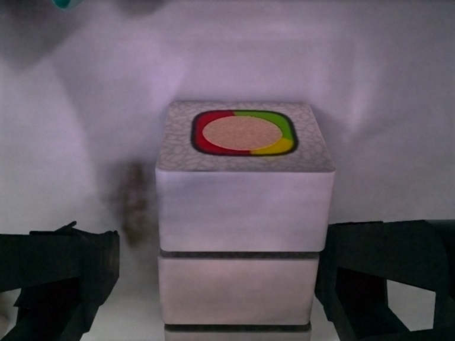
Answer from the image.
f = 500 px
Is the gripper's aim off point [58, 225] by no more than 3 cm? No
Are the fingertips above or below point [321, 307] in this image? Above
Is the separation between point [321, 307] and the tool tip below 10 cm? Yes
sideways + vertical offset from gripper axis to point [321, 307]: Right 3.7 cm, down 3.1 cm
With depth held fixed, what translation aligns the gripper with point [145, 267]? Left 2.1 cm, down 1.3 cm
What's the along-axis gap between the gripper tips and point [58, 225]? 0.5 cm
